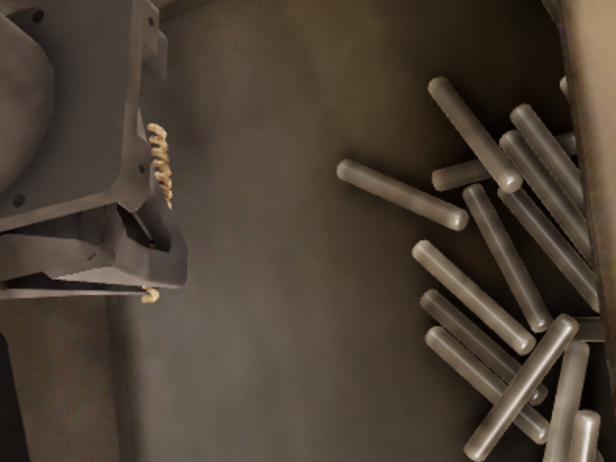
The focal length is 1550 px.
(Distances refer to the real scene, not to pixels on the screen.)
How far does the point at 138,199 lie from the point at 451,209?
0.147m

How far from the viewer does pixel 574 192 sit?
0.476 m

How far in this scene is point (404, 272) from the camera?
20.49 inches

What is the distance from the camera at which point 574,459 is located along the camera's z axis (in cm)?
45.0

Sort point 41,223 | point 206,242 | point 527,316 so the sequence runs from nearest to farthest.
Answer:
point 41,223 < point 527,316 < point 206,242

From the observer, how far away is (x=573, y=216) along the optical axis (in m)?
0.477

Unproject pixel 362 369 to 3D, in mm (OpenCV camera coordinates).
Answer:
(19, 47, 524)

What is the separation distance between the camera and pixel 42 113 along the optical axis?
39.9cm

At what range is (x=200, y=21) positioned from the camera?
59.1cm

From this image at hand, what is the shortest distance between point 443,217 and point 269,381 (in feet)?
0.299

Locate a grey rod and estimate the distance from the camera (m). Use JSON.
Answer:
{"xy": [548, 342], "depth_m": 0.470}

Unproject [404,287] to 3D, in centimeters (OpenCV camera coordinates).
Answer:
(3.2, 1.9, 51.9)

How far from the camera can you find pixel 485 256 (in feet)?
1.651

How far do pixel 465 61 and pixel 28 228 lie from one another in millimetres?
177

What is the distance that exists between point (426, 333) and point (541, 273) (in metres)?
0.046

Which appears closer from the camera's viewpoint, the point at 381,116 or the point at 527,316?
the point at 527,316

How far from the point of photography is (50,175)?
393mm

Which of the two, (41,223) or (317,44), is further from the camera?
(317,44)
